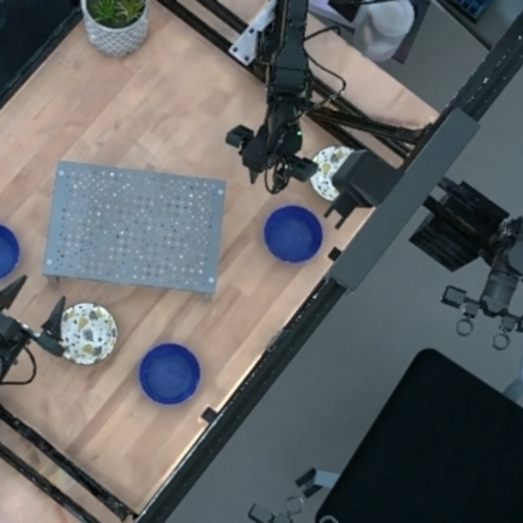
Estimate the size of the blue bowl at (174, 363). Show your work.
Physical size ~ 11.9 cm
Opposite edges: (170, 342), (170, 405)
Apparent size = 405 - 342 = 63 px
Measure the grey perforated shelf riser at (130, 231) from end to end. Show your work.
Physical size ~ 31.7 cm
Opposite edges: (49, 222), (220, 242)
Apparent size = sqrt((220 - 49)**2 + (242 - 222)**2) = 172 px
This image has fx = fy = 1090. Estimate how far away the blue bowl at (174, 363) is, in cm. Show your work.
Depth = focal length * physical size / apparent size = 1090 * 11.9 / 63 = 205.9 cm
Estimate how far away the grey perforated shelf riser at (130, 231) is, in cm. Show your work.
Depth = focal length * physical size / apparent size = 1090 * 31.7 / 172 = 200.9 cm
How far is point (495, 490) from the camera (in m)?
2.47
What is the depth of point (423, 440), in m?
2.48
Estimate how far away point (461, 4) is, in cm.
224.6
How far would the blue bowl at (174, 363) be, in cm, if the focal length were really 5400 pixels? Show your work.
Depth = focal length * physical size / apparent size = 5400 * 11.9 / 63 = 1020.0 cm
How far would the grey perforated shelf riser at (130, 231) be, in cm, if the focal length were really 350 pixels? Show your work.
Depth = focal length * physical size / apparent size = 350 * 31.7 / 172 = 64.5 cm
